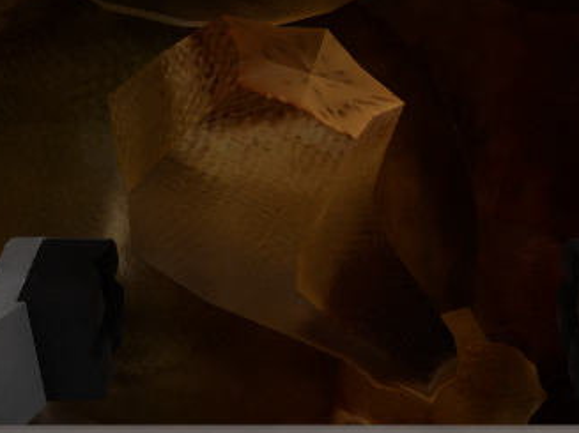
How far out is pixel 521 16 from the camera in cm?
28.5

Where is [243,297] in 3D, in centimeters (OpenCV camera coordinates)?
(-0.6, 1.0, 13.1)

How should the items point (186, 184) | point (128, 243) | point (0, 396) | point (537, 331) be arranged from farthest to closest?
1. point (537, 331)
2. point (128, 243)
3. point (0, 396)
4. point (186, 184)

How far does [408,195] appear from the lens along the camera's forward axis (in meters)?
0.194

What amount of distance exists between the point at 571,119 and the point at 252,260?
18.1cm

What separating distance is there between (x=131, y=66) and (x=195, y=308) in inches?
1.64

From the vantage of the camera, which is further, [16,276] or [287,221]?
[16,276]

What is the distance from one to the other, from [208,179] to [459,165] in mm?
123

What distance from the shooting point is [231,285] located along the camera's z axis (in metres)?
0.127

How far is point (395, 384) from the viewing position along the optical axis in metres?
0.174

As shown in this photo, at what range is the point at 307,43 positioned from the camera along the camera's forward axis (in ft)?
0.305

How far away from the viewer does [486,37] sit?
278 millimetres

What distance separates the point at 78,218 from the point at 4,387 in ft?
0.126

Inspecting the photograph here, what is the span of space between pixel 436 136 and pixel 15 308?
0.340ft

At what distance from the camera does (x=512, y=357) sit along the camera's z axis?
0.600ft

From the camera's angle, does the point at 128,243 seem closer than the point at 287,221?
No

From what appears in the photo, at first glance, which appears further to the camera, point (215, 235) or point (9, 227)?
point (9, 227)

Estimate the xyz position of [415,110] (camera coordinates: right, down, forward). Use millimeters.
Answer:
(25, -21, 205)

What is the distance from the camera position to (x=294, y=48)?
9.2cm

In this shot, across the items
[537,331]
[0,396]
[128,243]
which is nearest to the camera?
[0,396]

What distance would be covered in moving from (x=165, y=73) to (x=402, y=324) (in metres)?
0.058

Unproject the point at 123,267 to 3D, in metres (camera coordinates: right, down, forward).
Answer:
(-0.027, 0.008, 0.168)

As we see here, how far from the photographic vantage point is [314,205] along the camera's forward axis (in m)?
0.101
